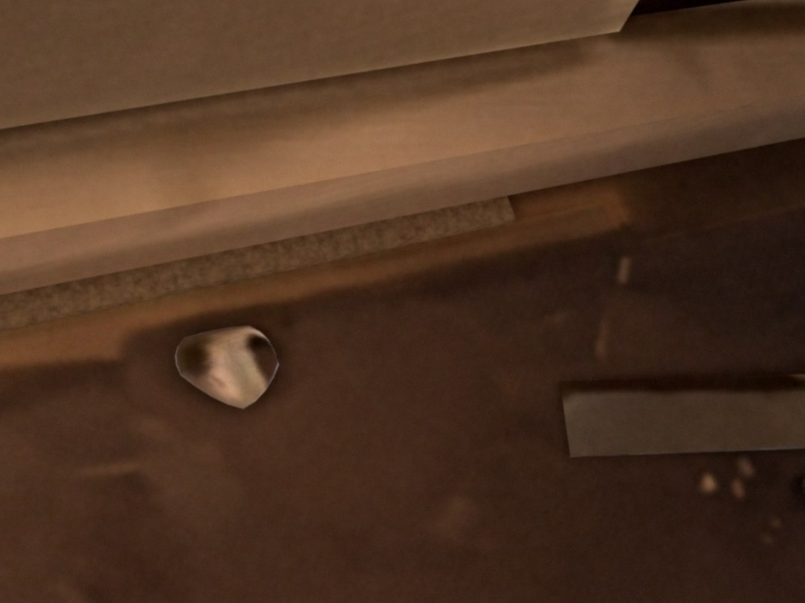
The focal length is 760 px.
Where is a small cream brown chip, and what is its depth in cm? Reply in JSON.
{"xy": [240, 382], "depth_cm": 23.5}
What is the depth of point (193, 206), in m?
0.181
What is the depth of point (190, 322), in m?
0.256
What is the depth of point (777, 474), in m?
0.279
